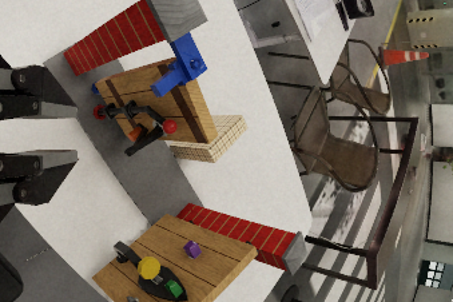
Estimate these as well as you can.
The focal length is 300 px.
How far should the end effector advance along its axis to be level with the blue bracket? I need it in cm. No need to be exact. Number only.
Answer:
10
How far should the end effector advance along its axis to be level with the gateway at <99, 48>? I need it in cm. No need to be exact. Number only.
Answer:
16
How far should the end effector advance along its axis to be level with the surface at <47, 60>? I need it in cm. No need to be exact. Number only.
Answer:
22
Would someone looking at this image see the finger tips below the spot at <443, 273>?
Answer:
no
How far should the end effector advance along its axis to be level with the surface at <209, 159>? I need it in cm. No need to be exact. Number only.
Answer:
33
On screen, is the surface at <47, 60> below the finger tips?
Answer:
no
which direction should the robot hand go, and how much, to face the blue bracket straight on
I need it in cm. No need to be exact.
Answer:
right: 4, up: 4
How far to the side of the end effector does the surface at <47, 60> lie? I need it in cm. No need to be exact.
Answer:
left: 15
